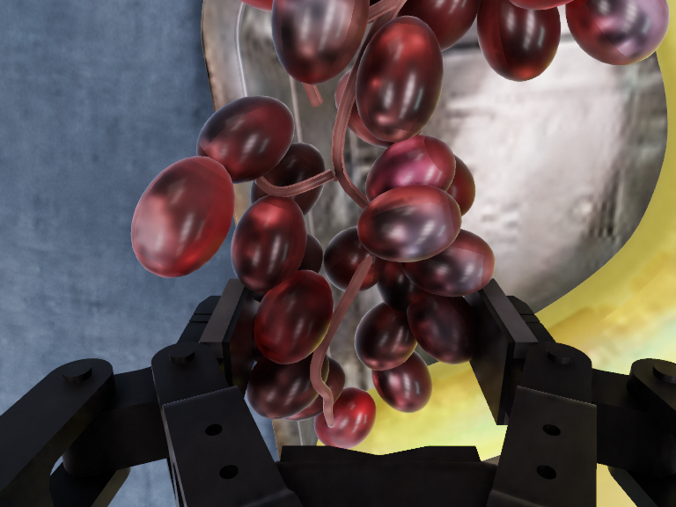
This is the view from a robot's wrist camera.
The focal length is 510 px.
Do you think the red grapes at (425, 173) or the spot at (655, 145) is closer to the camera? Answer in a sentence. Depth-wise, of the red grapes at (425, 173) and the spot at (655, 145), the nearer is the red grapes at (425, 173).
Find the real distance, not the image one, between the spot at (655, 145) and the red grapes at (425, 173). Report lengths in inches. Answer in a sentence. A straight line from the spot at (655, 145) to the red grapes at (425, 173) would be 4.1 inches long.
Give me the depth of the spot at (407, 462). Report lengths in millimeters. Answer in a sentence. The range from the camera to the spot at (407, 462) is 77 millimeters.
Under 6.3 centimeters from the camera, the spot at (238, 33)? Nope.
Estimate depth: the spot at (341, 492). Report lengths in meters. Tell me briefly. The spot at (341, 492) sits 0.072 meters from the camera.
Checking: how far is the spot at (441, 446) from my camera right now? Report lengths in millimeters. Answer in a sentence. From the viewpoint of this photo, the spot at (441, 446) is 82 millimeters away.
